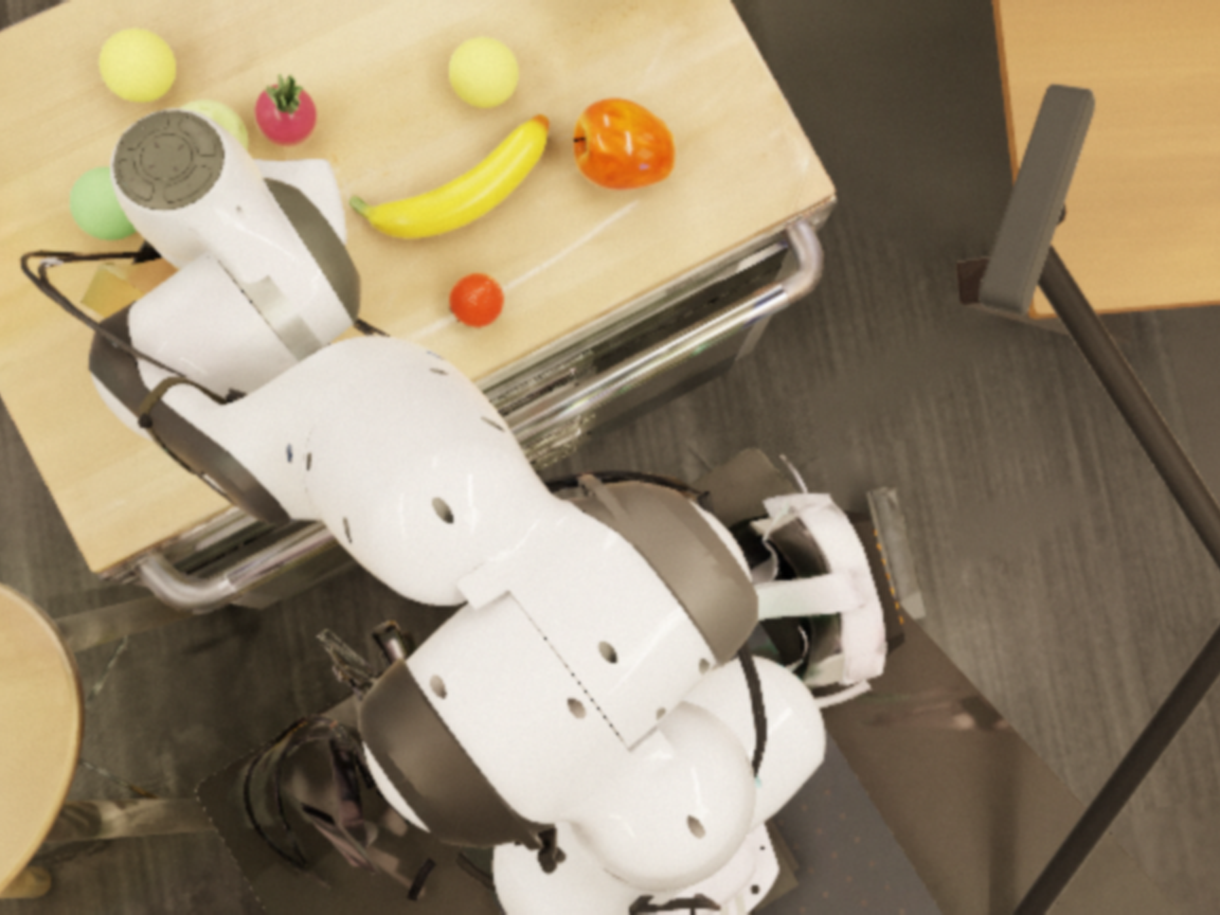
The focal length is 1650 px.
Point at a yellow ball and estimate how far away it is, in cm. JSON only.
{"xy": [142, 64], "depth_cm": 135.6}
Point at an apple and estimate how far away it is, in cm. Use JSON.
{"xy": [621, 145], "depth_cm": 137.2}
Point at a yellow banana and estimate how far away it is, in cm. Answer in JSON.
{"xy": [414, 219], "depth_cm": 138.5}
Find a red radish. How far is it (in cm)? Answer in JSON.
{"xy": [293, 123], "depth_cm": 136.6}
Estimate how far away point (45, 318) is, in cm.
137.6
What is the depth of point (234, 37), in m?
1.424
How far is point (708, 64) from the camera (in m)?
1.468
